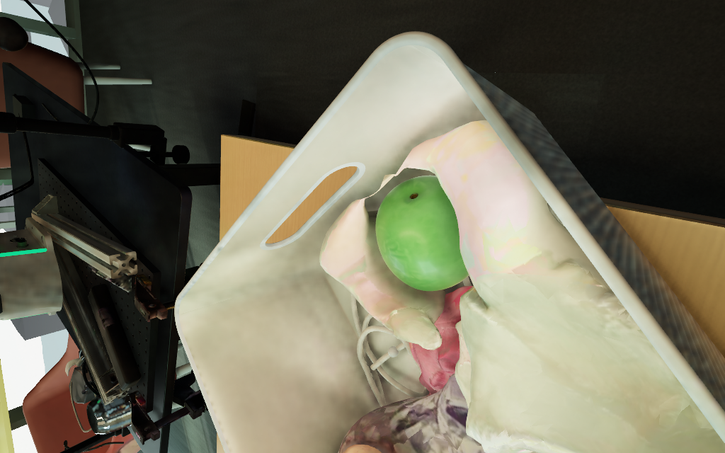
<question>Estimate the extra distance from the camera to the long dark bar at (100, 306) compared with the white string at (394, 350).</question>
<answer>35.5 centimetres.</answer>
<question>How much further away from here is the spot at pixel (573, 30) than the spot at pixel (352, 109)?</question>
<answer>68.5 centimetres.</answer>
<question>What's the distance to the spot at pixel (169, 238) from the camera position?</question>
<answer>57.5 centimetres.</answer>
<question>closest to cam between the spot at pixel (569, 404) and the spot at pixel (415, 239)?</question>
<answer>The spot at pixel (569, 404).</answer>
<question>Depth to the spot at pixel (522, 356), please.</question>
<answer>18.6 centimetres.</answer>
